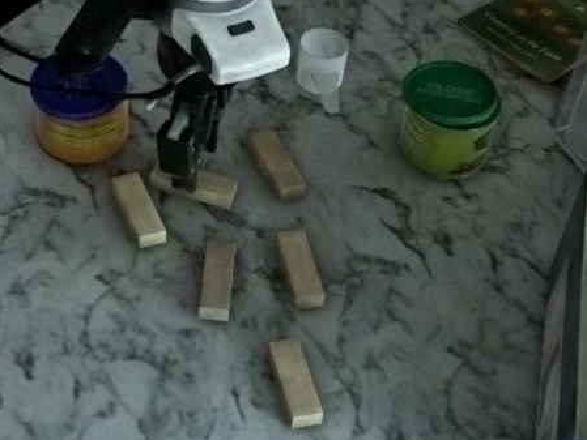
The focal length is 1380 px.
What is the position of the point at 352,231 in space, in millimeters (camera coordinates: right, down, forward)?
(52, 10, 1223)

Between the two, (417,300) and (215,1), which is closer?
(215,1)

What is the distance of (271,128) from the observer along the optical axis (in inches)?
51.30

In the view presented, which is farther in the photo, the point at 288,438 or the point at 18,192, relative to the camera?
the point at 18,192

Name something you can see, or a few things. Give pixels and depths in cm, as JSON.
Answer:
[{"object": "green container", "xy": [439, 85], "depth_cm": 127.0}, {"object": "wooden block", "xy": [283, 361], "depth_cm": 109.7}, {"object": "can", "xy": [424, 148], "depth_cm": 126.2}]

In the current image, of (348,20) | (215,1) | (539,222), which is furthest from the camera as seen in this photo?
(348,20)

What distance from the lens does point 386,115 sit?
1.332 meters

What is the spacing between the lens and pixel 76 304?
3.718 feet

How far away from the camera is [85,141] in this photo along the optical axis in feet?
4.008

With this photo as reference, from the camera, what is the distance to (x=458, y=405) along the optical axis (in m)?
1.105

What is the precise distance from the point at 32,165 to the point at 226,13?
11.50 inches

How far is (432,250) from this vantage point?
3.994 feet

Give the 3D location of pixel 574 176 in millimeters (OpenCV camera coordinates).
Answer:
(262, -40, 1300)

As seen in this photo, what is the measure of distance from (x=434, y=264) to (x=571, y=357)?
22.0 centimetres

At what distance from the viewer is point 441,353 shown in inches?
44.86

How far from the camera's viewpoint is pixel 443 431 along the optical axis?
108.6 cm

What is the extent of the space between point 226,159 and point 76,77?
0.157 m

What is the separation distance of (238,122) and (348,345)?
277mm
